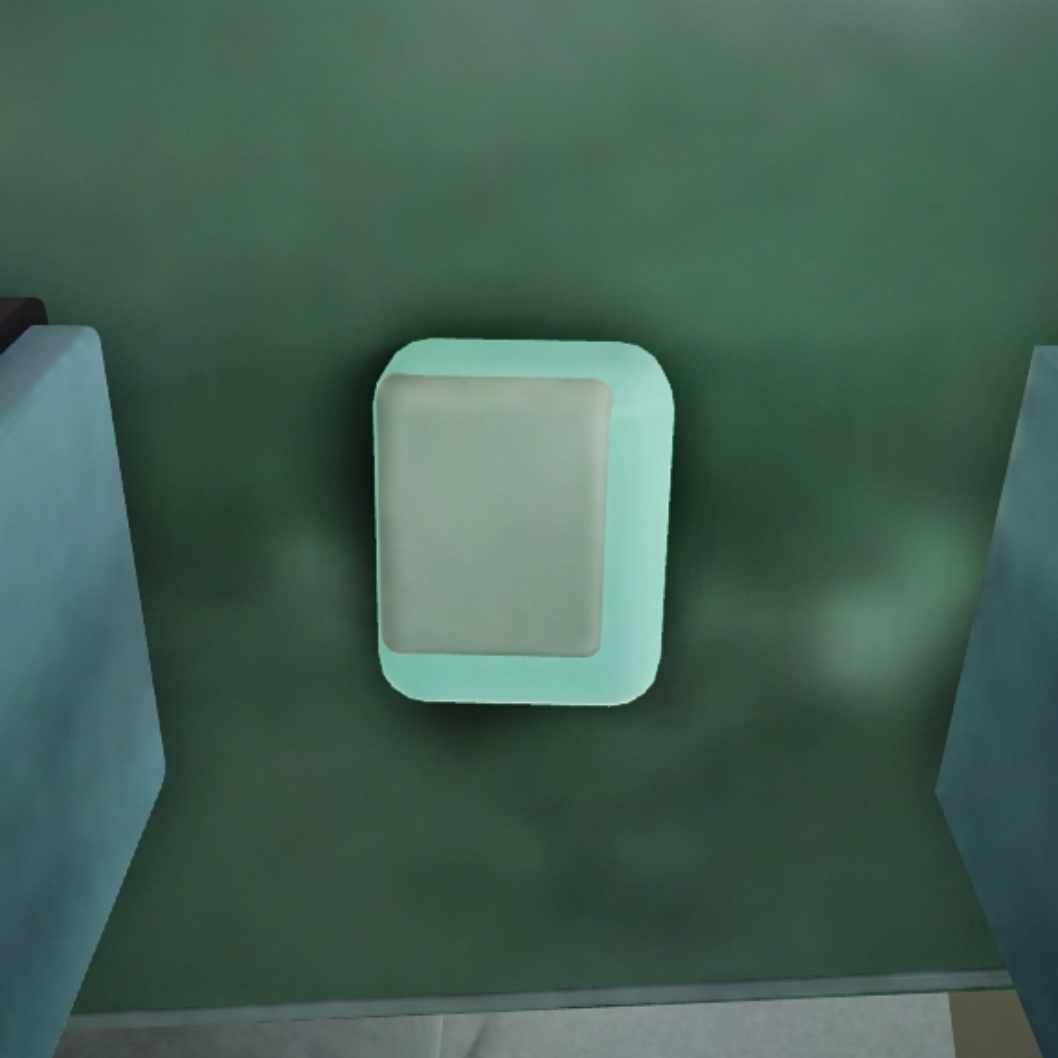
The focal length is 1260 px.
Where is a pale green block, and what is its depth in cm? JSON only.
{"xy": [472, 491], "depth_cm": 8.2}
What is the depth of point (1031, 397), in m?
0.062
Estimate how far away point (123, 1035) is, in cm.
34.4
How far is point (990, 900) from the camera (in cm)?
6.6
